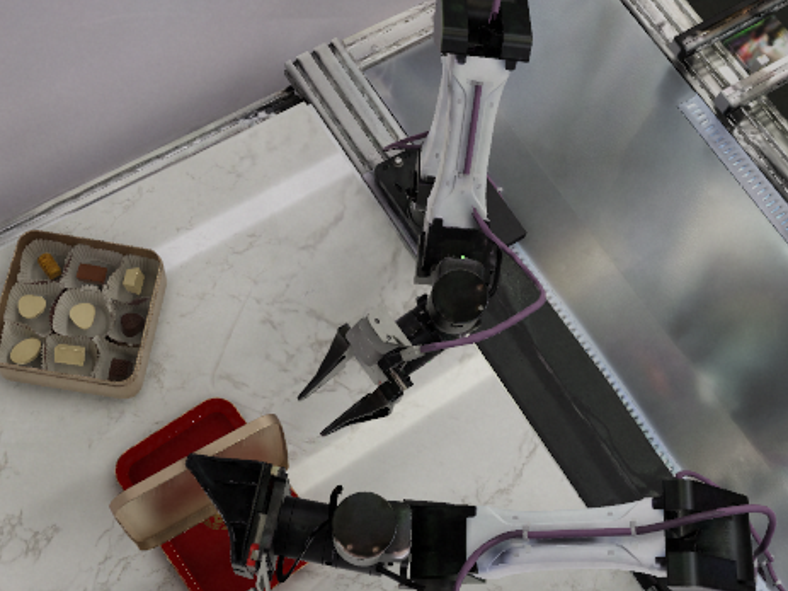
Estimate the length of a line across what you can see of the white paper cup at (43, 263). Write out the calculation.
Actual size ≈ 5.7 cm
Opposite edges: (20, 259), (66, 268)
Apparent size = sqrt((66 - 20)^2 + (268 - 259)^2) = 47 px
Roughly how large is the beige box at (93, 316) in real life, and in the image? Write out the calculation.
Actual size ≈ 19.7 cm
Opposite edges: (0, 300), (156, 328)
Apparent size = sqrt((156 - 0)^2 + (328 - 300)^2) = 158 px
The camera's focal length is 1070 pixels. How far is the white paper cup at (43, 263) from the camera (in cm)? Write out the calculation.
Depth = focal length * actual size / apparent size = 1070 * 5.7 / 47 = 129.8 cm
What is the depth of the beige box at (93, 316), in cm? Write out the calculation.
Depth = focal length * actual size / apparent size = 1070 * 19.7 / 158 = 133.4 cm
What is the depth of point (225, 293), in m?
1.413
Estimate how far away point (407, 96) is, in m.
1.543
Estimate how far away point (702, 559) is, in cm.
89.9
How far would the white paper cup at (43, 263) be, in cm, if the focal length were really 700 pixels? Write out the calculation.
Depth = focal length * actual size / apparent size = 700 * 5.7 / 47 = 84.9 cm
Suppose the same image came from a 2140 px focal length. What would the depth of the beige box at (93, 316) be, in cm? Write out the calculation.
Depth = focal length * actual size / apparent size = 2140 * 19.7 / 158 = 266.8 cm
